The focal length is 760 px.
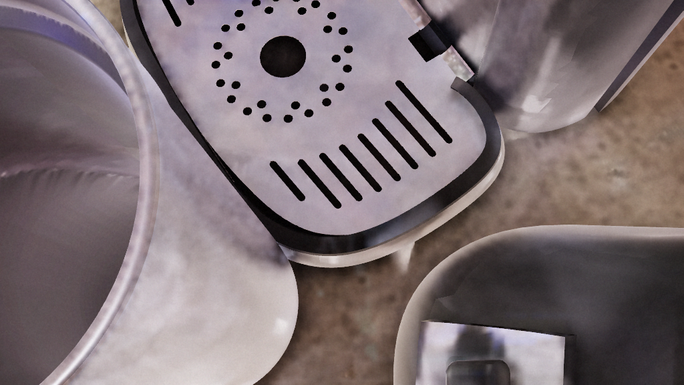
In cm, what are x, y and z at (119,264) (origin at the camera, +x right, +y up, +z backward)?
(-8.1, -2.6, -27.8)

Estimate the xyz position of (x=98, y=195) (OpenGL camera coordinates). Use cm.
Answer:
(-7.4, -0.1, -23.1)

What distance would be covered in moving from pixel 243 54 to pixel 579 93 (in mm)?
126

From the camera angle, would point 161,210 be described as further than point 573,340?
No

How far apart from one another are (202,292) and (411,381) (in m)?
0.111

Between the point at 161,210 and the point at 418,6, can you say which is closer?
the point at 161,210

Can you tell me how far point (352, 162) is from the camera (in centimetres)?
29.7

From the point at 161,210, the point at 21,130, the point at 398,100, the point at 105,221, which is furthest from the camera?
the point at 398,100

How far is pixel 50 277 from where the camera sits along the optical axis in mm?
230

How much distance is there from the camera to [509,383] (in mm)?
194

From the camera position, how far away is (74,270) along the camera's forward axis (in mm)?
245

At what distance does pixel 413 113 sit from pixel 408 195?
32 mm

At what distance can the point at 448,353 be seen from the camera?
8.23 inches

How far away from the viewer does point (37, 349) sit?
0.208 meters

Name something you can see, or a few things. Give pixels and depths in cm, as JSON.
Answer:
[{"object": "coffee maker drip tray", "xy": [206, 105], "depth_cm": 28.8}]

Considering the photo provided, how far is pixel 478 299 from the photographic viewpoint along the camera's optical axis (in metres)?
0.212

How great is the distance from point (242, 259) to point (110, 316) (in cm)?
7.2

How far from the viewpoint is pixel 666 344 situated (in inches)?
7.14
